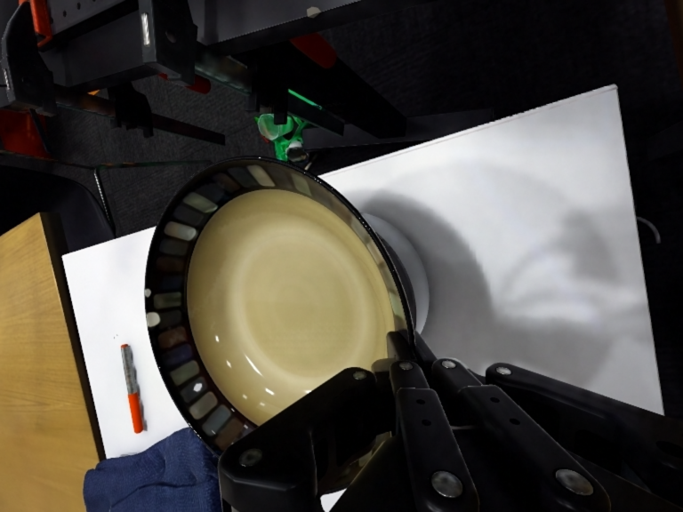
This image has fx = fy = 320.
(1) Along the viewing direction, how far away is the spot at x=566, y=308? (Unit: centimeters) Answer in a sentence.
Solution: The camera is 22.0 centimeters from the spot at x=566, y=308.
(2) Along the viewing direction, how far away is the spot at x=572, y=309? (Unit: centimeters) Answer in a sentence.
Solution: The camera is 21.8 centimeters from the spot at x=572, y=309.
(3) Along the viewing direction, how far away is the spot at x=120, y=67? (Unit: centimeters) Answer in a sentence.
Solution: The camera is 28.4 centimeters from the spot at x=120, y=67.
(4) Along the viewing direction, how far away is the spot at x=527, y=84? (Unit: centimeters) Answer in a sentence.
Solution: The camera is 79.0 centimeters from the spot at x=527, y=84.
(5) Along the viewing direction, how far away is the spot at x=133, y=220? (Unit: centimeters) Answer in a sentence.
Solution: The camera is 163.2 centimeters from the spot at x=133, y=220.
(6) Along the viewing direction, how far away is the spot at x=561, y=311? (Unit: centimeters) Answer in a sentence.
Solution: The camera is 22.1 centimeters from the spot at x=561, y=311.
